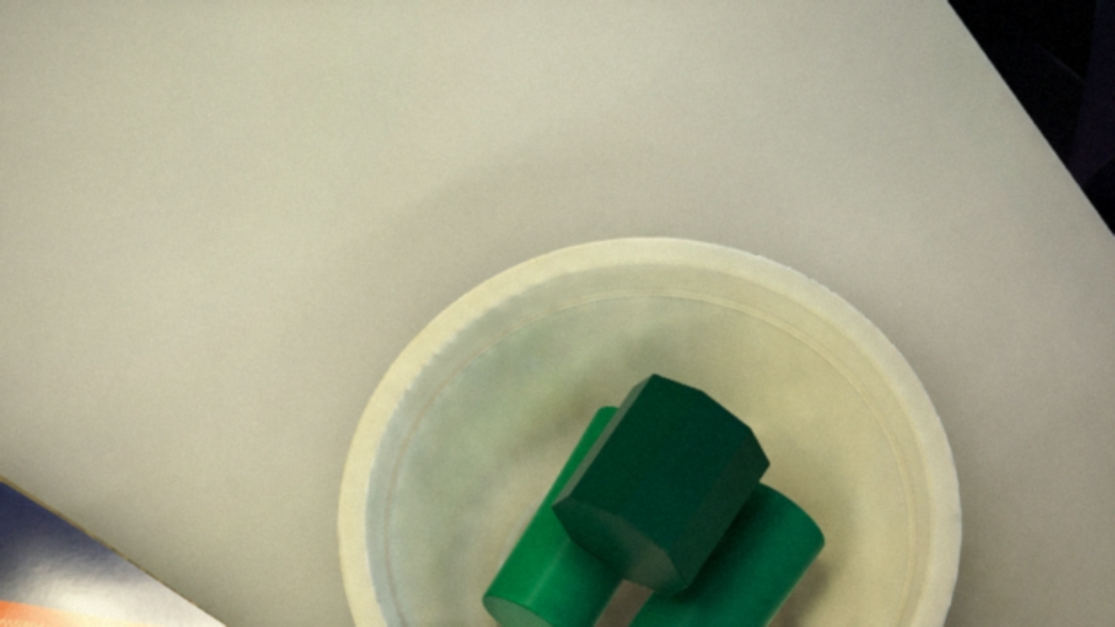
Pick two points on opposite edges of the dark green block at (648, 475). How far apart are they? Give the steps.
Physical size ≈ 4.0 cm
Edges: (596, 439), (726, 529)
Size in pixels = √((726 − 596)² + (529 − 439)²) = 158 px
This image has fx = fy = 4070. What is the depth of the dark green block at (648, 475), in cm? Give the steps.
Distance from the camera = focal length × physical size / size in pixels = 4070 × 4.0 / 158 = 103.0 cm
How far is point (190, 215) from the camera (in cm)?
111.7
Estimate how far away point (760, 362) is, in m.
1.056
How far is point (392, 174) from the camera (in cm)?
112.0
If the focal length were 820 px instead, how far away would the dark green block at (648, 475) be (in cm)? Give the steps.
Distance from the camera = focal length × physical size / size in pixels = 820 × 4.0 / 158 = 20.8 cm
